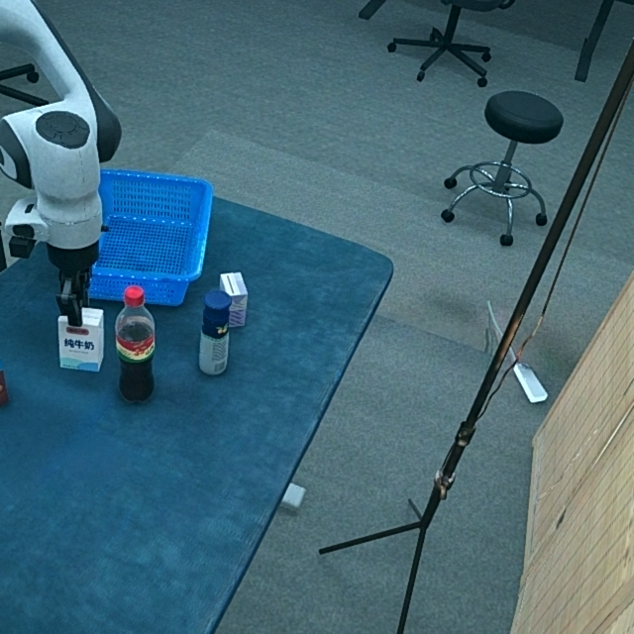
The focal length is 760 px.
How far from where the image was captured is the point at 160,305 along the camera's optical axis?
1523mm

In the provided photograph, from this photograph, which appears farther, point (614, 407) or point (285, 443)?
point (614, 407)

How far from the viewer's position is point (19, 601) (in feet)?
3.458

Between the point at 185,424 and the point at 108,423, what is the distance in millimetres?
130

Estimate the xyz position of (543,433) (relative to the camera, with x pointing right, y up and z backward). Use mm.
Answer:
(702, -361, -2343)

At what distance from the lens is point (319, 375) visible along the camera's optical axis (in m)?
1.445

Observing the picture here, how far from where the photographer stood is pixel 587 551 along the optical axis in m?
1.498

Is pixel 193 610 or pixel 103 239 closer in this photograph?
pixel 193 610

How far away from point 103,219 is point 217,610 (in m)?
0.924

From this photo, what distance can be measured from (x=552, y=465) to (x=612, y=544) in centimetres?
78.0

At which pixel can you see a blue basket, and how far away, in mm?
[199, 229], 1552 mm

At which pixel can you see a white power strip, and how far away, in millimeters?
(529,386), 2587 millimeters

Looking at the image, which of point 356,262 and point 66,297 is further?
point 356,262

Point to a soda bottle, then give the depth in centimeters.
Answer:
(137, 339), 121.9 centimeters

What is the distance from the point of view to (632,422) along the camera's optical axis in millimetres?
1551

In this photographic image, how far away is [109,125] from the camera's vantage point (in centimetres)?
110.7

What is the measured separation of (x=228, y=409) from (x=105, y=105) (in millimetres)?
556

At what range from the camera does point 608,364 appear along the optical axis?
6.187 ft

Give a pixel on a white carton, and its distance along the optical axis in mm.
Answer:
(79,347), 1250 mm

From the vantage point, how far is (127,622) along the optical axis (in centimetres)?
105.4

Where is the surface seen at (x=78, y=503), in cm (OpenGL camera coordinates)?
(-37.1, -29.1, -117.7)
